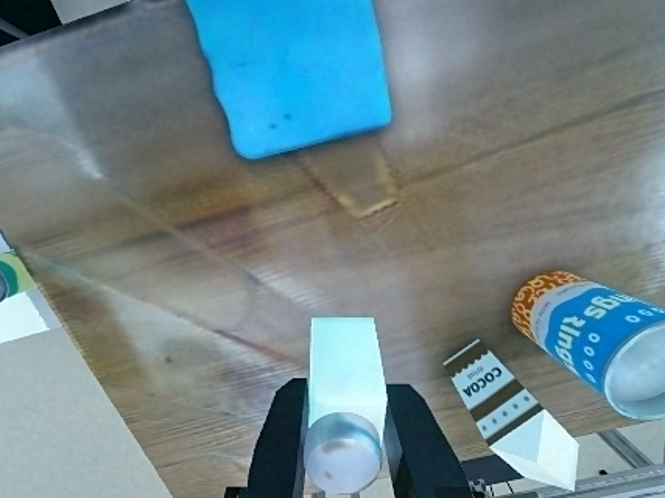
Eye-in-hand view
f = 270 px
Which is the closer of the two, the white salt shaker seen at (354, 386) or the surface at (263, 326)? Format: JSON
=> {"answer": "white salt shaker seen at (354, 386)"}
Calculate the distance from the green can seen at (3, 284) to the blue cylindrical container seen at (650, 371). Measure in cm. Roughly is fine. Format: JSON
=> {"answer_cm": 60}
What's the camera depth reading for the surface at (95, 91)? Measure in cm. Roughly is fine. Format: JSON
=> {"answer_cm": 18}
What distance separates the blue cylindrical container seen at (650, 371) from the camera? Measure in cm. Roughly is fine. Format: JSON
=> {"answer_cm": 16}
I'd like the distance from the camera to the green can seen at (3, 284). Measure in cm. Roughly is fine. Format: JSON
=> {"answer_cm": 32}
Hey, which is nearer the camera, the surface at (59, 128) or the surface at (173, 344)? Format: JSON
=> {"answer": "surface at (59, 128)"}
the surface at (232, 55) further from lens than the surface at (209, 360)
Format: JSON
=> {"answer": false}
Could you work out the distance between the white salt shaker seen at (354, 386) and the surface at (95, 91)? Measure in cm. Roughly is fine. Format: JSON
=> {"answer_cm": 25}
